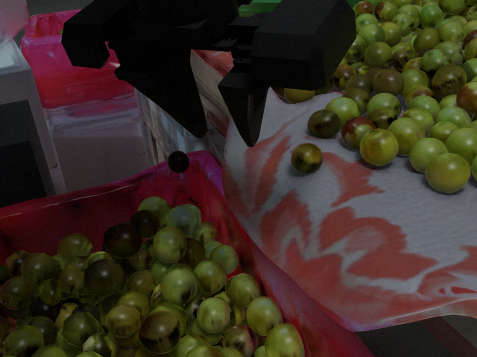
Am I right that the round fruit at <308, 160> is wider than 4 cm? Yes or no?
no

Find the distance between the round fruit at <308, 160> and the camera. Measure in centimeters. Tell me briefly.
The round fruit at <308, 160> is at a depth of 42.6 cm.

